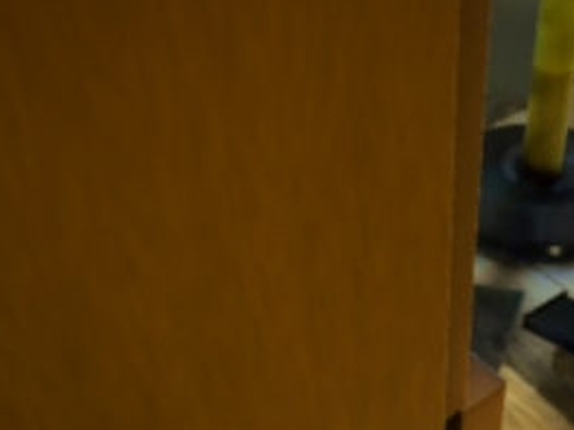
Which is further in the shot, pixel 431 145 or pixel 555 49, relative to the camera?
pixel 555 49

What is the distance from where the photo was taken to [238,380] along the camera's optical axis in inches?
5.45

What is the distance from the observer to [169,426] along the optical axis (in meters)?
0.134

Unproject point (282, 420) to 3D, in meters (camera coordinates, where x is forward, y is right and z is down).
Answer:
(0.151, -0.001, 0.035)

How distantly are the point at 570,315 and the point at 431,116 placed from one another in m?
0.975

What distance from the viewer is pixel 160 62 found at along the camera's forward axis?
103 mm

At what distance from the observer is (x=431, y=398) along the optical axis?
0.178m

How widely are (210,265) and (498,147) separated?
4.533ft

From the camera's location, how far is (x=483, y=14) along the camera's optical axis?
0.463ft

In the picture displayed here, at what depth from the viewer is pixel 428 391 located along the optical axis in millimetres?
176

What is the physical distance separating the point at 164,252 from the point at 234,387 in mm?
32

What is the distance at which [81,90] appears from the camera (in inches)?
3.91

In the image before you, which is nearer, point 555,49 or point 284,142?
point 284,142

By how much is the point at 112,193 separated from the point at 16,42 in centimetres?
2.2

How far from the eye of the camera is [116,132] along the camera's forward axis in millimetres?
104

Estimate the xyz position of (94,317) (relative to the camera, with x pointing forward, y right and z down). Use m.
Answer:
(0.115, -0.024, 0.013)

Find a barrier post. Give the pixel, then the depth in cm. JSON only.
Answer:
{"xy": [553, 173], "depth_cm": 136.4}
